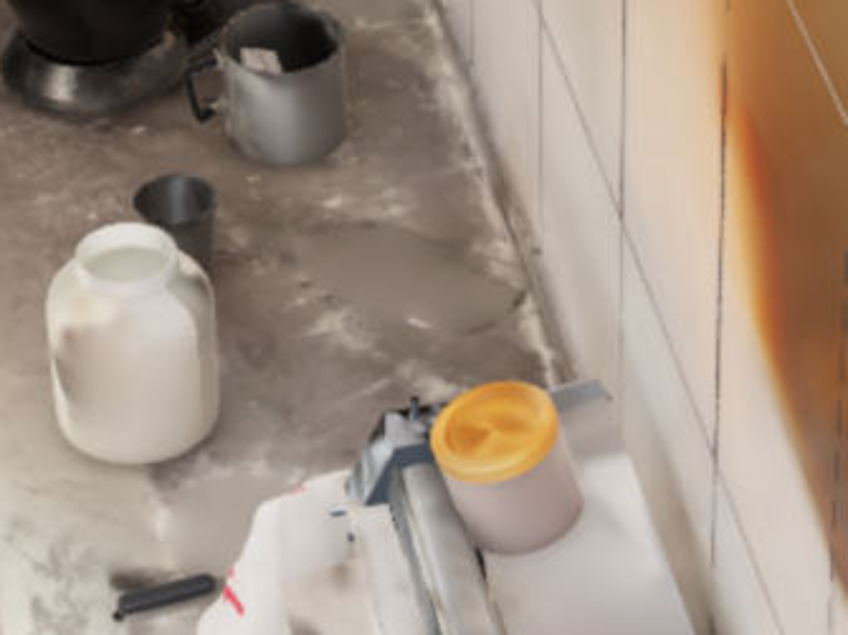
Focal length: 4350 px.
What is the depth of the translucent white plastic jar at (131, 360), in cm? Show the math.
Real size ≈ 21.8 cm
Edges: (125, 222), (137, 462)
Apparent size = √((137 − 125)² + (462 − 222)²) = 240 px
Distance from the camera = focal length × real size ÷ apparent size = 4350 × 21.8 ÷ 240 = 395.1 cm
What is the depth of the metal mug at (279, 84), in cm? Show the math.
Real size ≈ 16.1 cm
Edges: (184, 84), (346, 84)
Apparent size = 346 − 184 = 162 px
Distance from the camera = focal length × real size ÷ apparent size = 4350 × 16.1 ÷ 162 = 432.3 cm
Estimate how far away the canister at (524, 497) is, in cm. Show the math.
Real size ≈ 10.1 cm
Edges: (463, 518), (579, 479)
Apparent size = √((579 − 463)² + (518 − 479)²) = 122 px
Distance from the camera = focal length × real size ÷ apparent size = 4350 × 10.1 ÷ 122 = 360.1 cm
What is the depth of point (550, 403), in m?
3.517
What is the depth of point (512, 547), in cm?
354.4
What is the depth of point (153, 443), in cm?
395.3
